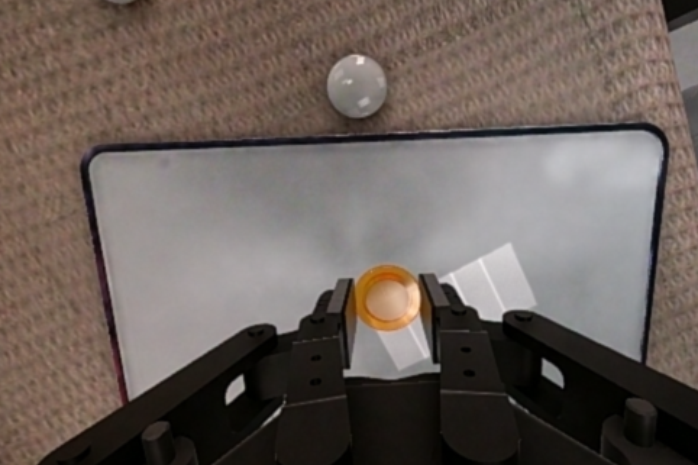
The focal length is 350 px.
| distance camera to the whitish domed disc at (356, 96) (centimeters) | 17 |
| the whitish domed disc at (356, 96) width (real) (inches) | 1 |
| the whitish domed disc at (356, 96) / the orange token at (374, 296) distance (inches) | 4 |
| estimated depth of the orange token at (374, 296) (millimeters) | 151 |
